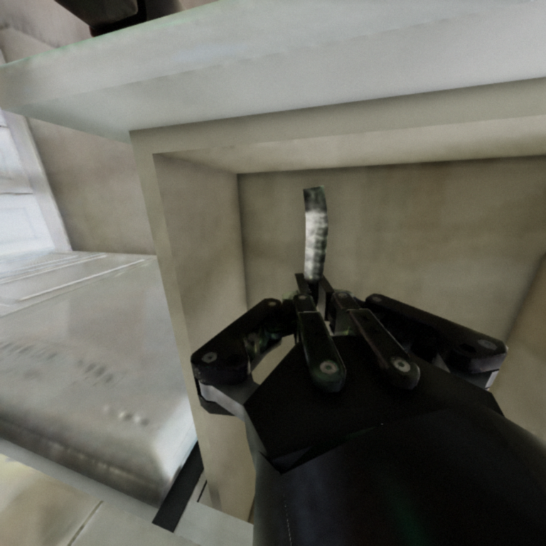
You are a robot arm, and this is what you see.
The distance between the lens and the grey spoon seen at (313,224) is 14.2 cm.
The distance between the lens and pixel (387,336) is 8.5 cm.
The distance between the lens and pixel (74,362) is 32.8 cm.
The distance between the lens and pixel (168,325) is 42.1 cm.
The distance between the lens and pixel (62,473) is 21.8 cm.
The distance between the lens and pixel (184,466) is 21.8 cm.
